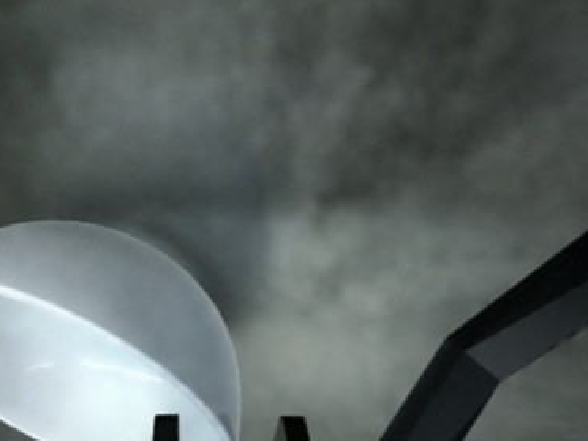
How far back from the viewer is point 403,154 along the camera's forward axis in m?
0.100

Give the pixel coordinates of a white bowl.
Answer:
[139,342]

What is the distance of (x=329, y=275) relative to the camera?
0.123m

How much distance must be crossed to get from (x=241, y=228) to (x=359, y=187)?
0.111 feet

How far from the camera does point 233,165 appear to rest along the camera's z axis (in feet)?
0.346

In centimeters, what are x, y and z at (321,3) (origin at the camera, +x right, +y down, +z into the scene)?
(0.2, -3.7, 8.6)

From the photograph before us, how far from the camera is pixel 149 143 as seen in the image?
0.104 meters

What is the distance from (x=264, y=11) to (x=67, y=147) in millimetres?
65

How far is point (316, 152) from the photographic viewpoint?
0.102 m

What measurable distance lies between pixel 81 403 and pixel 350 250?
13.4cm

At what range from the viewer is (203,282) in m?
0.132

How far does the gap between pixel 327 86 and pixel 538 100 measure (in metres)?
0.037

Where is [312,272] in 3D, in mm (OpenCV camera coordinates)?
(3, 18, 123)

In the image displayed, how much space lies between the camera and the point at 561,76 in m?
0.090

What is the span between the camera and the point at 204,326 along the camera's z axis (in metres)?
0.096
